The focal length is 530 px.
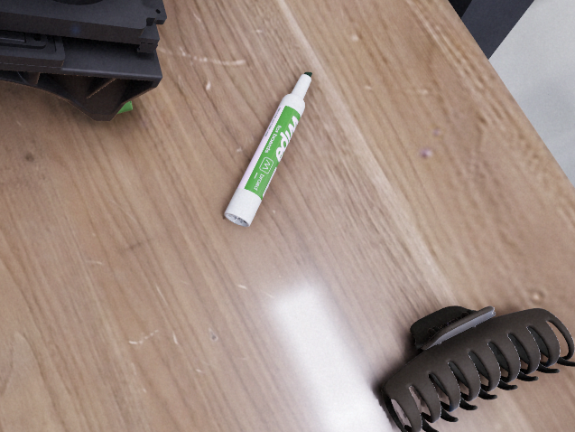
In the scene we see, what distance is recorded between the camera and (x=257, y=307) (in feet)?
1.068

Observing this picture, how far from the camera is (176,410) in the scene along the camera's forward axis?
11.87 inches

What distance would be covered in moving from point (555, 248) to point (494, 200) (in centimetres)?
4.6

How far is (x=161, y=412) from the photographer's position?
30.0 cm

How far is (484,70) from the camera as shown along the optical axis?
1.281ft

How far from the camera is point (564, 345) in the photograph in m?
0.336

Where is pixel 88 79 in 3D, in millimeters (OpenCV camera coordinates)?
(-108, -74, 276)

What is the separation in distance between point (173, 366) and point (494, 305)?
19.9 centimetres

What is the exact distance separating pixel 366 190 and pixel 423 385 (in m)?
0.128

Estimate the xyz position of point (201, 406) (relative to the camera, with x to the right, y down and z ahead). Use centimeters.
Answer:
(-5.2, 11.4, 30.4)

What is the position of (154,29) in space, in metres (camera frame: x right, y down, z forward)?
(-0.065, -0.089, 0.252)

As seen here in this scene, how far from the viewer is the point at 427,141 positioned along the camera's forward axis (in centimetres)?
37.1

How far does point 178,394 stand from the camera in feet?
0.999

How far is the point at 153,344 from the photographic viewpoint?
31.2 centimetres

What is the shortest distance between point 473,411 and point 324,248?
0.128 metres

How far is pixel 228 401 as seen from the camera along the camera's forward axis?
1.005 feet

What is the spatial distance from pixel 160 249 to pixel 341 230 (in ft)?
0.385

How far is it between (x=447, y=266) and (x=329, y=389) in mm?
107
